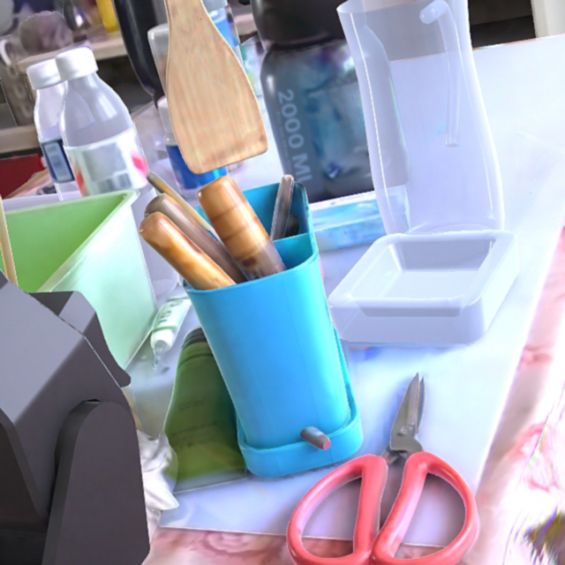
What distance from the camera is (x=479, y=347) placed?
0.676 metres

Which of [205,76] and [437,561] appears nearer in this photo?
[437,561]

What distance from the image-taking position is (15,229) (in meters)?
0.852

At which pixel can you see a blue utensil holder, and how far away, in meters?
(298, 356), 0.563 meters

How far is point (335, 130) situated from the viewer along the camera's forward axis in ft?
3.056

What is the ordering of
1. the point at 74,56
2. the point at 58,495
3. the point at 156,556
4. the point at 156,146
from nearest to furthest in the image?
the point at 58,495 < the point at 156,556 < the point at 74,56 < the point at 156,146

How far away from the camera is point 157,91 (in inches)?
60.51

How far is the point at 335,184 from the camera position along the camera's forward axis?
952 millimetres

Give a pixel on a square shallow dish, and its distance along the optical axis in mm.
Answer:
(401, 305), 688 mm

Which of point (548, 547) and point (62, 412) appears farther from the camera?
point (548, 547)

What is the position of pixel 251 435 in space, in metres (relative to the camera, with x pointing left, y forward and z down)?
(0.019, 0.592, 0.093)

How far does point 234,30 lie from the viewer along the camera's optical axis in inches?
50.03

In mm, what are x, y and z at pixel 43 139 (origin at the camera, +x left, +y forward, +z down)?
(217, 890, -131)

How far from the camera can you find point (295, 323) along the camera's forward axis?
21.77 inches

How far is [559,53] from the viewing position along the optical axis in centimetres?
131.2

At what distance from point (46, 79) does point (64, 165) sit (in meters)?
0.078

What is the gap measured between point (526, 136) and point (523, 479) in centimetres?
58.3

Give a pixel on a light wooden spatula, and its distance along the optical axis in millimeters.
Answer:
(223, 94), 587 millimeters

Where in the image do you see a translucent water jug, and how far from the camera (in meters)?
(448,161), 0.760 meters

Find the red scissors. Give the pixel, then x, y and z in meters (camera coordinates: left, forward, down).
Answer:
(367, 525), at (-0.045, 0.516, 0.128)

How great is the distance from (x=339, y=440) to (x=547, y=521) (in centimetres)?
12.7

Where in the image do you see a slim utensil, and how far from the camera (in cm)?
[285,183], 66.4 cm

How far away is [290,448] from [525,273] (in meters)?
0.275
